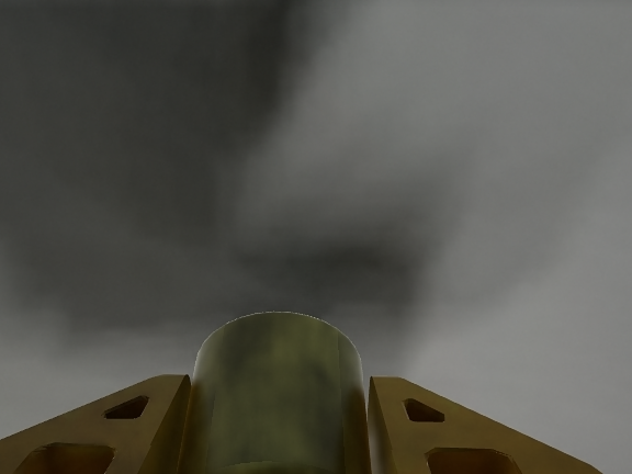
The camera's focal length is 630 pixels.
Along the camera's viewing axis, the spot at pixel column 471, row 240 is 12.5 centimetres out.
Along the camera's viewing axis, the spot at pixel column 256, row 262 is 12.3 centimetres out.
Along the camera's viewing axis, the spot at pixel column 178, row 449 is 9.9 centimetres out.
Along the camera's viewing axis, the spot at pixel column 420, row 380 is 15.3 centimetres out.
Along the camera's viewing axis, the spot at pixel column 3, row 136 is 10.1 centimetres out.
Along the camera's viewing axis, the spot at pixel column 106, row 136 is 10.2 centimetres out.
